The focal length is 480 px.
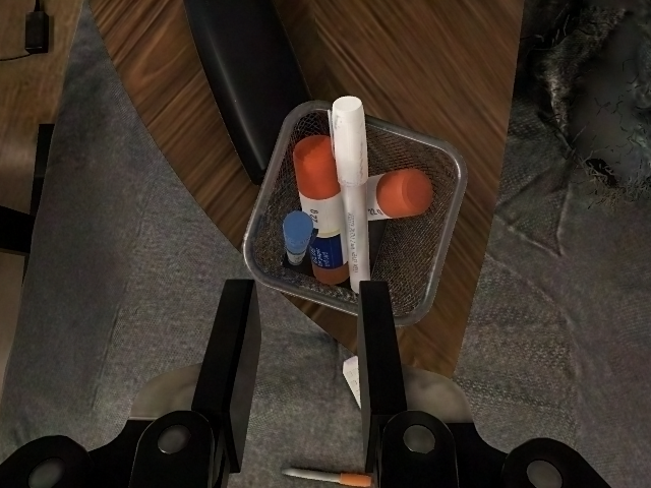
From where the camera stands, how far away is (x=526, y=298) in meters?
0.802

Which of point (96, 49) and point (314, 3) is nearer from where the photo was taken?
point (314, 3)

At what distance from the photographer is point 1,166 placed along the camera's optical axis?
1.280 metres

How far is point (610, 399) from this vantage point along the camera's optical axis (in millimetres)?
786

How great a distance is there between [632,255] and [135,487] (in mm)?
923

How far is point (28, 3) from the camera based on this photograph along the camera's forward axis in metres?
1.344

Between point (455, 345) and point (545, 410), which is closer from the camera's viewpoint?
point (455, 345)

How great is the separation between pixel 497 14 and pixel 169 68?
0.851 ft

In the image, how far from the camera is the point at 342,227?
288mm

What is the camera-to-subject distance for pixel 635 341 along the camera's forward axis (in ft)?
2.610

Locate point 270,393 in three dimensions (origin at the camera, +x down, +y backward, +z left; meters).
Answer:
(0.247, -0.789, 0.091)

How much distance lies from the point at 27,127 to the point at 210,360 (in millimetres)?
1471

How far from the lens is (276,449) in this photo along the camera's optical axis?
77.6 centimetres

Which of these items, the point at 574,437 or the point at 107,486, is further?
the point at 574,437

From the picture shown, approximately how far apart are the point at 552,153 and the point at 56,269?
882mm

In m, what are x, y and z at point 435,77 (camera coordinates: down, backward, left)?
(-0.128, -0.369, -0.085)

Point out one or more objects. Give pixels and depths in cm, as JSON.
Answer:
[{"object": "glue stick", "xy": [403, 198], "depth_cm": 25.8}, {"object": "white marker", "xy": [350, 108], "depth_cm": 22.6}, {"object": "gray orange rod", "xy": [340, 478], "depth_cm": 76.0}]

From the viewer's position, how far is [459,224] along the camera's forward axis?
1.162ft
